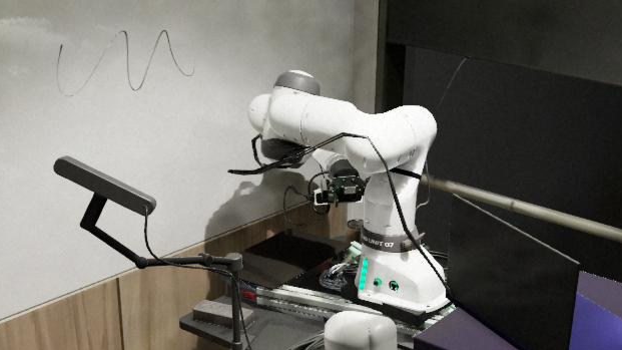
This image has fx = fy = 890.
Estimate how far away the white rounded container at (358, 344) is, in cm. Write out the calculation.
Real size ≈ 14.6 cm
Edges: (324, 342), (396, 342)
Size in the image = 396 − 324 = 72 px
Depth = focal length × real size / size in the image = 890 × 14.6 / 72 = 180.5 cm
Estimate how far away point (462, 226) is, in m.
1.711
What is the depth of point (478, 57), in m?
2.689
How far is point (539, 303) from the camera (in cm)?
154.9
